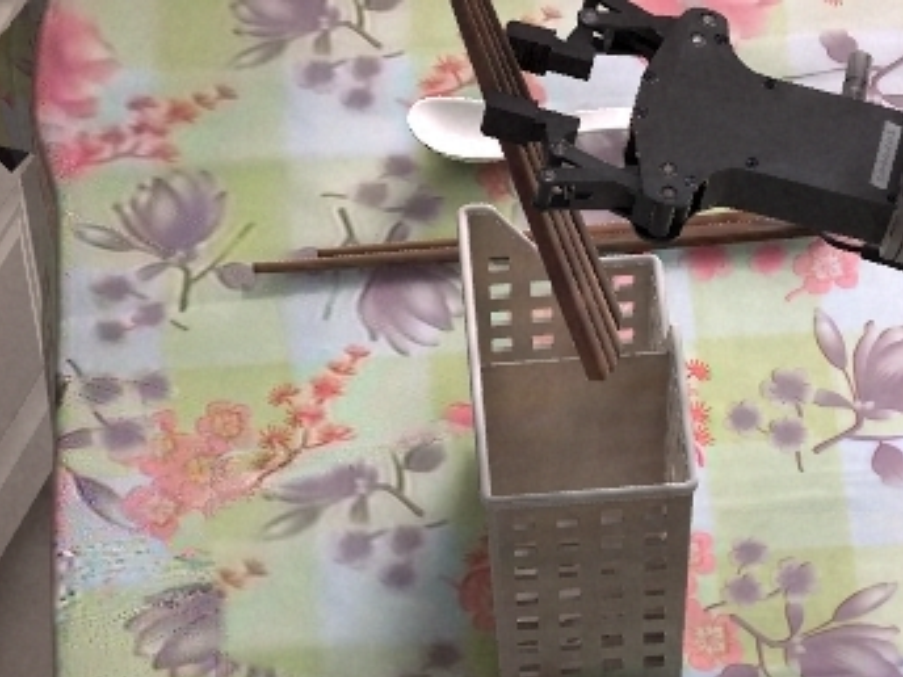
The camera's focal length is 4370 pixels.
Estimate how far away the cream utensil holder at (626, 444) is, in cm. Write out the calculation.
True span ≈ 8.7 cm
Edge pixels: (475, 455), (692, 436)
Span in pixels = √((692 − 475)² + (455 − 436)²) = 218 px
Distance from the camera = focal length × true span / span in pixels = 4370 × 8.7 / 218 = 174.4 cm
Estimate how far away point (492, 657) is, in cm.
185.5
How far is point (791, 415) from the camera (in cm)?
193.2
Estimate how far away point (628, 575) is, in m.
1.770
